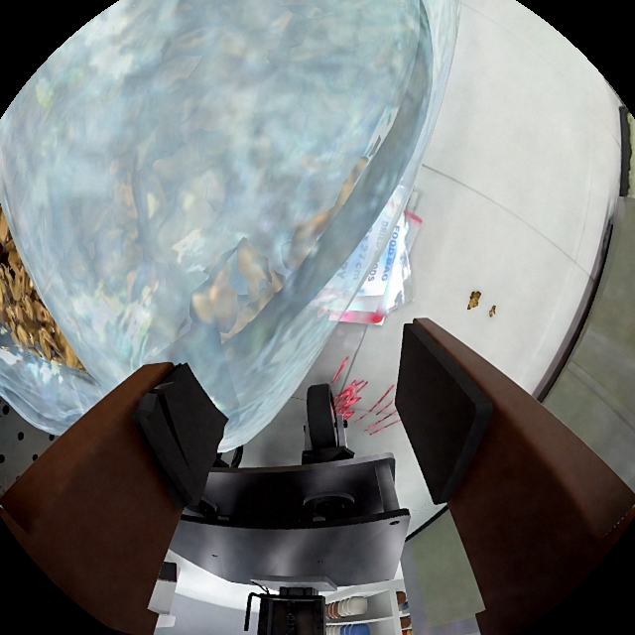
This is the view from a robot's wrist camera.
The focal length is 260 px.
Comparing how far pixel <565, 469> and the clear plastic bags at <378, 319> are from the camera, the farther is the clear plastic bags at <378, 319>.
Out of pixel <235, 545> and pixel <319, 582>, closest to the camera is pixel <235, 545>.
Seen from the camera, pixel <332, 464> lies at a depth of 12 inches.
